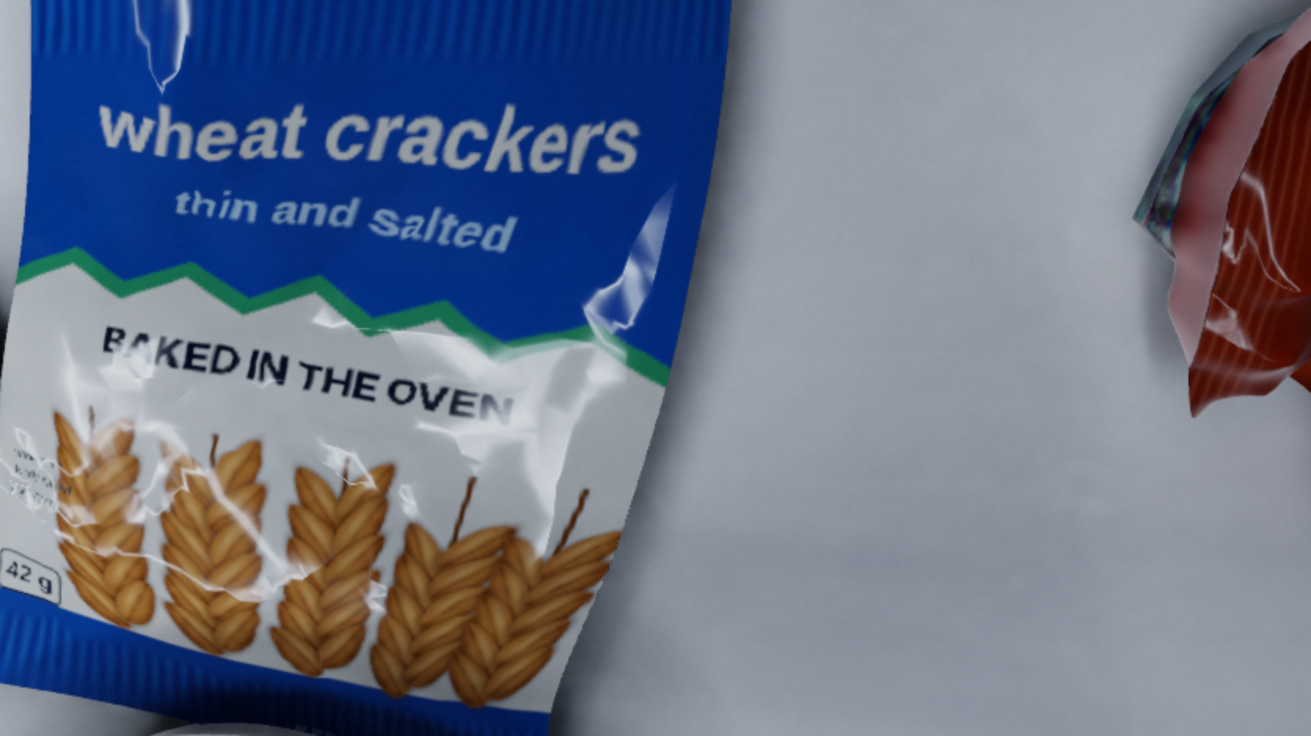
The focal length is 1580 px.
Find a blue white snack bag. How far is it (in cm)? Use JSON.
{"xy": [451, 259], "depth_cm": 30.3}
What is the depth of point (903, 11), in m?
0.31
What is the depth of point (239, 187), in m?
0.29
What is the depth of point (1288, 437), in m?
0.34
